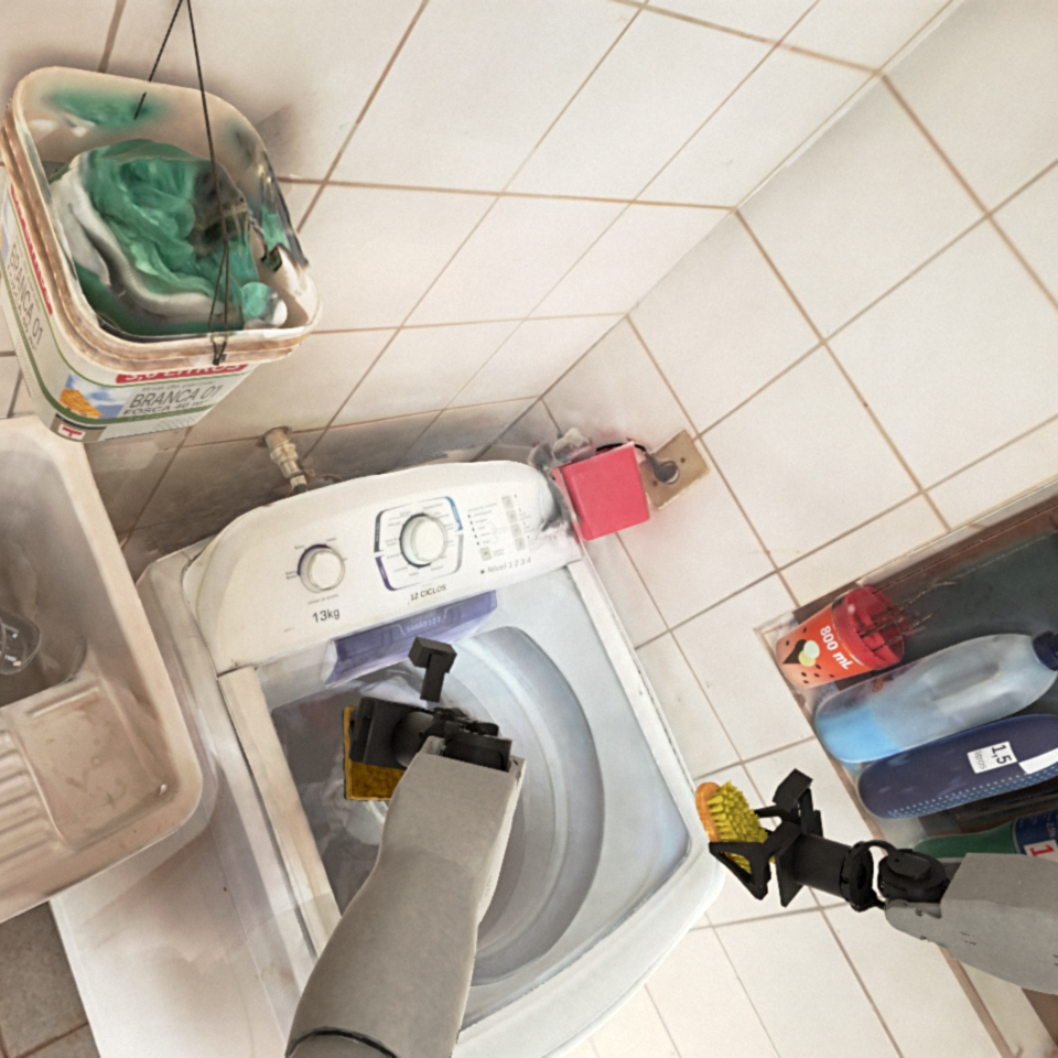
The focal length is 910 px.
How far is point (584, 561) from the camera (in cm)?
135.9
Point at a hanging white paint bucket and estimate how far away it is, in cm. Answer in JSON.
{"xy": [120, 203], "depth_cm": 54.8}
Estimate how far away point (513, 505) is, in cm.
126.7
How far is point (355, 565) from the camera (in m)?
1.098
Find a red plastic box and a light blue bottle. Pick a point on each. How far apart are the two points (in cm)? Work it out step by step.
Red plastic box: pixel (592, 490), depth ~ 130.6 cm
Light blue bottle: pixel (875, 726), depth ~ 117.3 cm
Gap in the image plane ~ 46.1 cm
Depth gap = 130.6 - 117.3 = 13.3 cm
Straight-line distance = sqrt(gap in the image plane**2 + depth gap**2) = sqrt(46.1**2 + 13.3**2) = 48.0 cm
